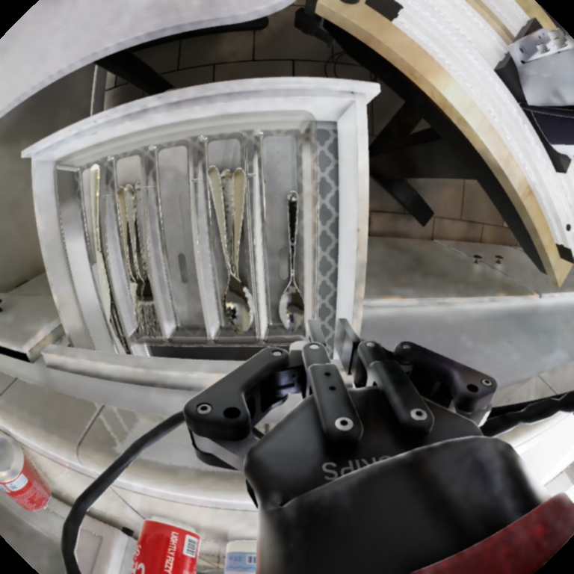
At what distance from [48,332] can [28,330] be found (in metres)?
0.035

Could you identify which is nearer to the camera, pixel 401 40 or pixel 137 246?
pixel 401 40

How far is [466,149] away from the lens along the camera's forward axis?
0.922 ft

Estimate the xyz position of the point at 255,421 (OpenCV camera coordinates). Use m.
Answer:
(-0.014, 0.059, 0.104)

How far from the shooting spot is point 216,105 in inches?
7.47

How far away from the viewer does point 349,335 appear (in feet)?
0.466

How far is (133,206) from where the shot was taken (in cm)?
28.1

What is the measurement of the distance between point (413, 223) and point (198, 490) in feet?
3.628

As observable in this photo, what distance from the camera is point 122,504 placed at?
0.556 ft

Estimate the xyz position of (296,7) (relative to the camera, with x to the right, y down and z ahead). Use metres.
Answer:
(0.038, -1.133, 0.618)

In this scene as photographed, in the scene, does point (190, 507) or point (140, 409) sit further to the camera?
point (140, 409)

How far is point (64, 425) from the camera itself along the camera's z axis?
0.144 m

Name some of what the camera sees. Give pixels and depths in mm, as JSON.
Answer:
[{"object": "small silver spoon", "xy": [290, 316], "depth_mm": 337}, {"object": "open drawer", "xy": [324, 96], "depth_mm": 184}]

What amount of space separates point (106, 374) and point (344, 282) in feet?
0.938

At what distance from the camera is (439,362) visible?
0.104 m

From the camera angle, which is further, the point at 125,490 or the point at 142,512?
the point at 142,512

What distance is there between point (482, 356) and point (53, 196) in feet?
1.908

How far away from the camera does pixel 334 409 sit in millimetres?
76
